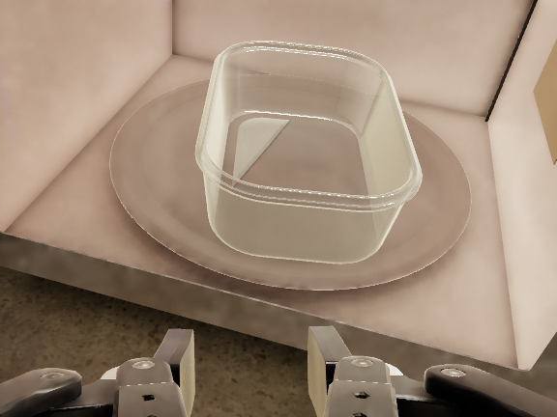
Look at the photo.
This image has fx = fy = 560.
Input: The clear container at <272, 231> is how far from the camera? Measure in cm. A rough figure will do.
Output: The camera is 32 centimeters from the clear container at <272, 231>.
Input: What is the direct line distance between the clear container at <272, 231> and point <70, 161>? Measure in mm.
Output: Best guess: 183 millimeters.
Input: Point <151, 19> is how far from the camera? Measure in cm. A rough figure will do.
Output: Roughly 50 centimeters from the viewpoint.
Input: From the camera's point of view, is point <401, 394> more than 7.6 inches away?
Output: No
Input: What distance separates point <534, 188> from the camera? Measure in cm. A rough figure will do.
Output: Roughly 36 centimeters.
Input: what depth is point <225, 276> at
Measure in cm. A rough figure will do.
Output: The depth is 34 centimeters.
